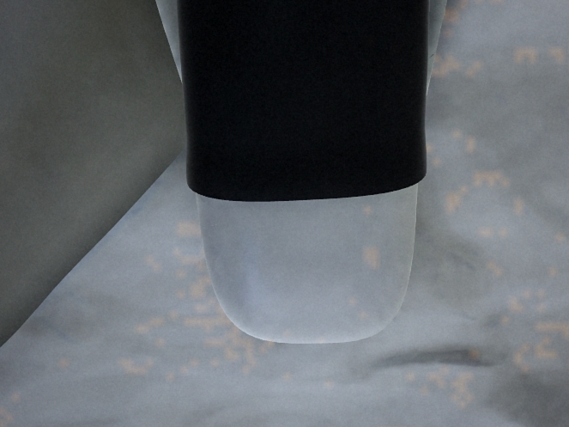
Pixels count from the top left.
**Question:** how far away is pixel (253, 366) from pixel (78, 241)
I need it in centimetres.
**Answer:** 3.5

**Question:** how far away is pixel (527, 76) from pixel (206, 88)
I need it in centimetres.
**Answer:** 6.5

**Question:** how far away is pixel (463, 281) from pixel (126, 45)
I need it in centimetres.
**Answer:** 6.0

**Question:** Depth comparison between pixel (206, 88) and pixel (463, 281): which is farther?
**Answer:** pixel (463, 281)

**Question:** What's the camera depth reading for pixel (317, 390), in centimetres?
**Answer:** 15.3

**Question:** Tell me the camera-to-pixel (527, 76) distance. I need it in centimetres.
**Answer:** 12.7

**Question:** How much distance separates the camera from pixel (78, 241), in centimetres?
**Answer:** 15.6

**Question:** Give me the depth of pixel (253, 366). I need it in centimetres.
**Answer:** 14.4

